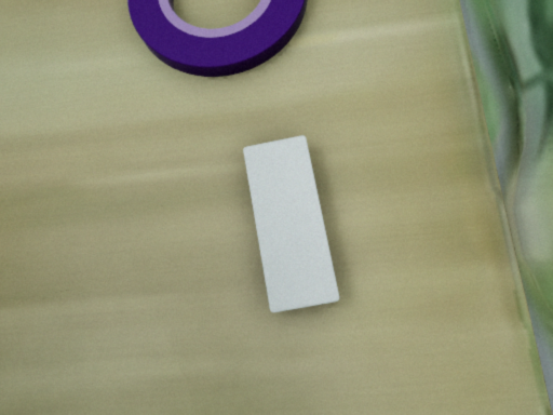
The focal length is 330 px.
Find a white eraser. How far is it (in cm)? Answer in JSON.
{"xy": [295, 273], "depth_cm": 10.1}
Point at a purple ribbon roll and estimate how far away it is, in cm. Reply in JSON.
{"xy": [170, 34], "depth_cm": 12.4}
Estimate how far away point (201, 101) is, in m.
0.125
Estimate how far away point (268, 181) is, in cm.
10.7
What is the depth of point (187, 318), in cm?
11.0
